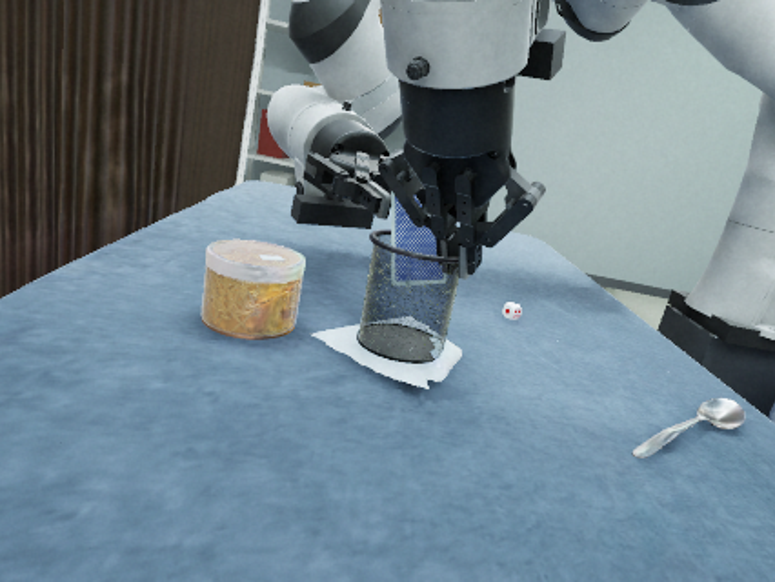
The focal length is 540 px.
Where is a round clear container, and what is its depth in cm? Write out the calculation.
Pixel: (224, 315)
Endpoints: (202, 300), (298, 309)
Span in the image = √((298 − 202)² + (309 − 300)²) = 96 px
Actual span ≈ 7.8 cm
Distance from the camera = focal length × actual span / span in the image = 540 × 7.8 / 96 = 43.9 cm
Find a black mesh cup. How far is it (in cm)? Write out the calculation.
Pixel: (395, 280)
Endpoints: (365, 292), (453, 303)
Span in the image = √((453 − 365)² + (303 − 292)²) = 89 px
Actual span ≈ 7.6 cm
Distance from the camera = focal length × actual span / span in the image = 540 × 7.6 / 89 = 46.1 cm
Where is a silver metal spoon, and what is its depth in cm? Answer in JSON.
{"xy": [714, 408], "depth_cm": 49.5}
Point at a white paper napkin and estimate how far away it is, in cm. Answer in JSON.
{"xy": [344, 342], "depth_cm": 47.3}
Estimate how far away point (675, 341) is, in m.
0.858
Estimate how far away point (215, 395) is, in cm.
35.6
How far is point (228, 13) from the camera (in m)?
1.227
